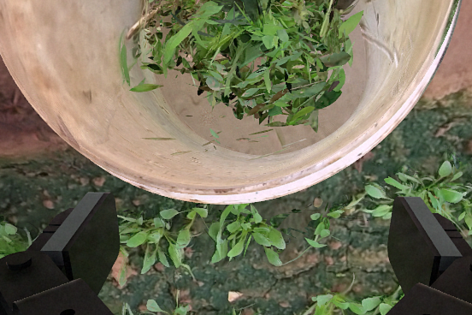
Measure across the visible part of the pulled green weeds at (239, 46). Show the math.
Physical span ≈ 18.1 cm
Opposite edges: (152, 27), (343, 70)
Span in the image = √((343 - 152)² + (70 - 27)²) = 196 px
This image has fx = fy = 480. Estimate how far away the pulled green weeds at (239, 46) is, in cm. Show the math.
Distance = focal length × physical span / span in the image = 480 × 18.1 / 196 = 44.3 cm
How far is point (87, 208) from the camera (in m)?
0.133
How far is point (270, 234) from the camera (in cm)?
59.9
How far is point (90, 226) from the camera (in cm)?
12.7
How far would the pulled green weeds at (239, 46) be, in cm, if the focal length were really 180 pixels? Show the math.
Distance = focal length × physical span / span in the image = 180 × 18.1 / 196 = 16.6 cm
